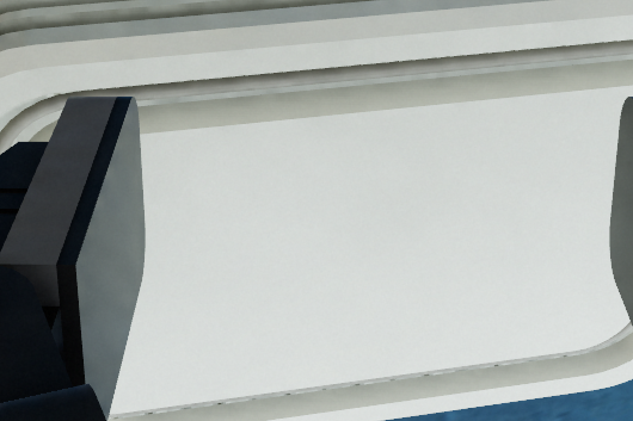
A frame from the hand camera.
With a tolerance of 0.04 m, is the gripper pointed at the surface at (x=376, y=220)?
a: No
b: Yes
a

With a tolerance of 0.04 m, is the gripper pointed at the surface at (x=437, y=283)?
a: No
b: Yes
a

Distance from the jaw tips to the surface at (x=437, y=283) along the approach axis?
a: 0.131 m
b: 0.091 m
c: 0.064 m
a

